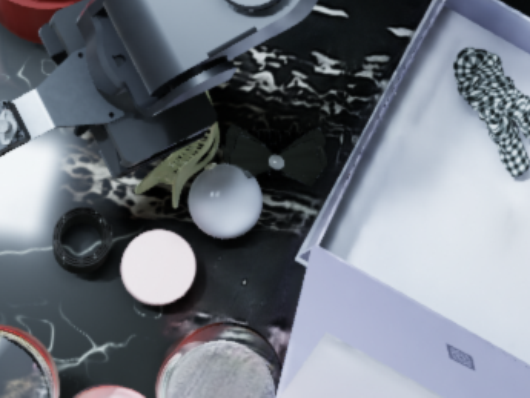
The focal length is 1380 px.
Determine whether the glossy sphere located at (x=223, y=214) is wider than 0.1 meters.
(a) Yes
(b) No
(b)
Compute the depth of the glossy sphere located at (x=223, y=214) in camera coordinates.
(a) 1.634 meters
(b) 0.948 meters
(b)
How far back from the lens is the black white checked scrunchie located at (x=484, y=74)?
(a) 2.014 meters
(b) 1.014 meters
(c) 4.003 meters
(b)
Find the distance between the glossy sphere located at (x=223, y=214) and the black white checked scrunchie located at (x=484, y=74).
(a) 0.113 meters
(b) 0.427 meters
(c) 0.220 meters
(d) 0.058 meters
(c)
